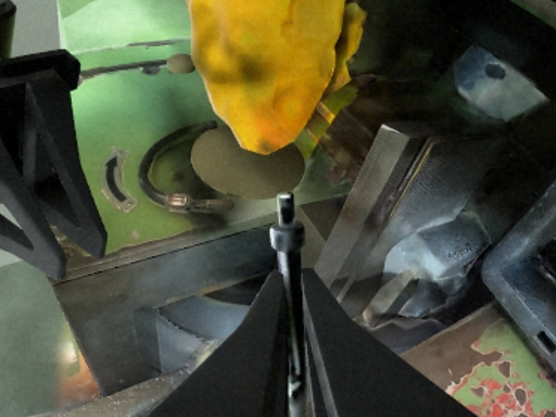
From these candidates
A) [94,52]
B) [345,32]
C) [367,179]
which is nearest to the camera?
[367,179]

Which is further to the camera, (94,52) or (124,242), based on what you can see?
(94,52)

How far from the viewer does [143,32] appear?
1.748 feet

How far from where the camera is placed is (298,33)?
1.058 feet

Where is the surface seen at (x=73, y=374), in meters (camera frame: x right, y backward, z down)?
(-0.259, -0.477, 0.209)

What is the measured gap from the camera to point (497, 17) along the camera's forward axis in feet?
1.290

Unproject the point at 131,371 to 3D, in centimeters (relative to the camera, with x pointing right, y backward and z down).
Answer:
(-15.8, -42.6, 17.5)

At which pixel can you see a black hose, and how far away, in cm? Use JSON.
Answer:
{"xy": [164, 142], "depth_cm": 37.2}

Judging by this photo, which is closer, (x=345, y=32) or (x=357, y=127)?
(x=345, y=32)

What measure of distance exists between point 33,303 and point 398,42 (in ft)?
1.874

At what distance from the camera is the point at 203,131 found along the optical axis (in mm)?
404

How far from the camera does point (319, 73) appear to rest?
36.6 centimetres

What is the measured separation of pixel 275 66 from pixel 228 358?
12.20 inches

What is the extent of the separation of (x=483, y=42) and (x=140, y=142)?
0.375 metres

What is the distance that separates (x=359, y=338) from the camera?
0.232 ft

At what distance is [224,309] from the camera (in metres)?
0.376

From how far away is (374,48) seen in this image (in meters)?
0.417

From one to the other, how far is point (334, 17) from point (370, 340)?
30.0cm

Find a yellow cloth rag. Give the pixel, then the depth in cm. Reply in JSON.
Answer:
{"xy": [243, 33], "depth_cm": 28.8}
